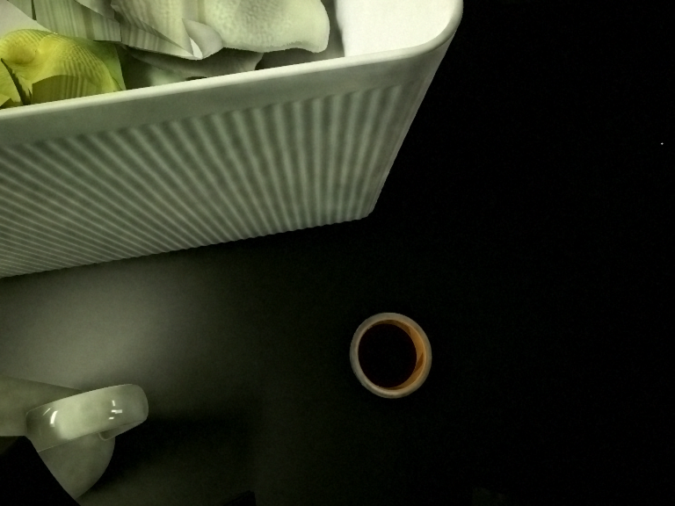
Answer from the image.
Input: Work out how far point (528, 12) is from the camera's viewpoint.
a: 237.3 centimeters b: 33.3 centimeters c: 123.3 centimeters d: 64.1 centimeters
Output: b
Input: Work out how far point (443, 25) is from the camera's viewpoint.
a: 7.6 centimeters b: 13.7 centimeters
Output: b
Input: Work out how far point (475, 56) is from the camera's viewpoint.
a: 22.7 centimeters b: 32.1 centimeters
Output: b
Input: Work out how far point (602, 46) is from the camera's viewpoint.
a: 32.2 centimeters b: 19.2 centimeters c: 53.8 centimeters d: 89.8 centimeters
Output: a
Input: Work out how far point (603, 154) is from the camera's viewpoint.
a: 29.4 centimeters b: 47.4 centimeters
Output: a
